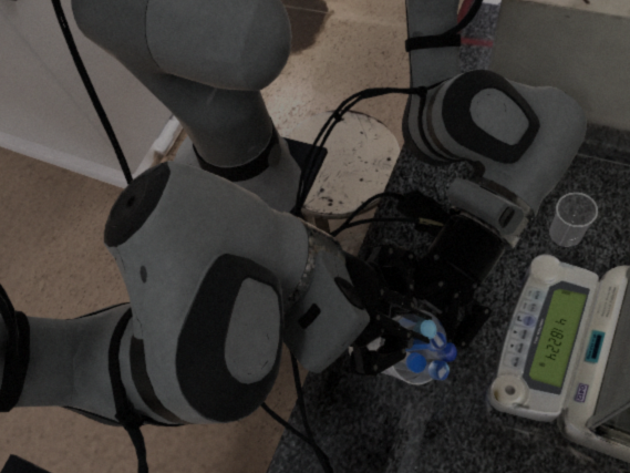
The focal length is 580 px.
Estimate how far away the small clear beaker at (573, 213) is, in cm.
81.8
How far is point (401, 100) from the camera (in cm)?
214.7
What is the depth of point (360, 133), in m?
1.422
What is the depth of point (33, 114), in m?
1.989
